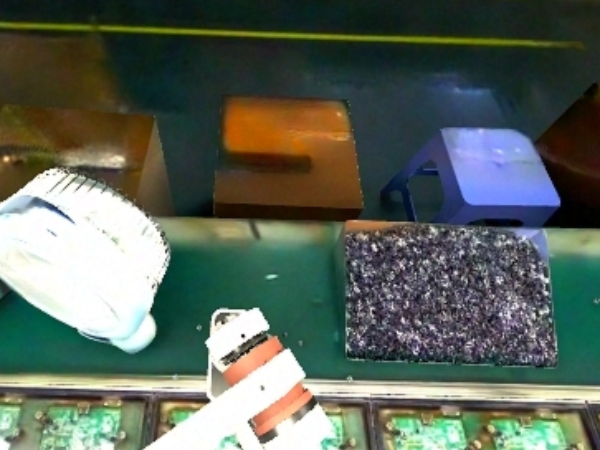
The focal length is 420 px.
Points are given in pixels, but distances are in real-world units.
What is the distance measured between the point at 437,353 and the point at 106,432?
49.0 centimetres

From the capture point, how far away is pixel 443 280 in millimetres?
716

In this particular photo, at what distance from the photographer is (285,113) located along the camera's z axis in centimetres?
116.8

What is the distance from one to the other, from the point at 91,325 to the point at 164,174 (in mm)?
724

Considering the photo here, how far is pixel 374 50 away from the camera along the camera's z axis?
2.149m

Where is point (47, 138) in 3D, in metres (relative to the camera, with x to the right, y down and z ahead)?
(-0.649, -0.222, 0.966)

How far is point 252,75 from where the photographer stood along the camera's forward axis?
194.7 cm

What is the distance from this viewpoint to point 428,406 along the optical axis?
2.257 ft

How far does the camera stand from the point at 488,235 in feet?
2.375

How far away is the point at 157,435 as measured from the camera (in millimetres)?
601

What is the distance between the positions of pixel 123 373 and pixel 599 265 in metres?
0.823

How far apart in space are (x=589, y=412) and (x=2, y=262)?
881mm

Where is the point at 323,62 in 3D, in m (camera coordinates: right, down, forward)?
(0.092, -0.823, 2.058)

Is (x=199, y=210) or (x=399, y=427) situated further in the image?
(x=199, y=210)

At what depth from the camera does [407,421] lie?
0.673 metres

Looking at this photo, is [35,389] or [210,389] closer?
[210,389]

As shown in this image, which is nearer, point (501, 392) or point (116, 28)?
point (501, 392)
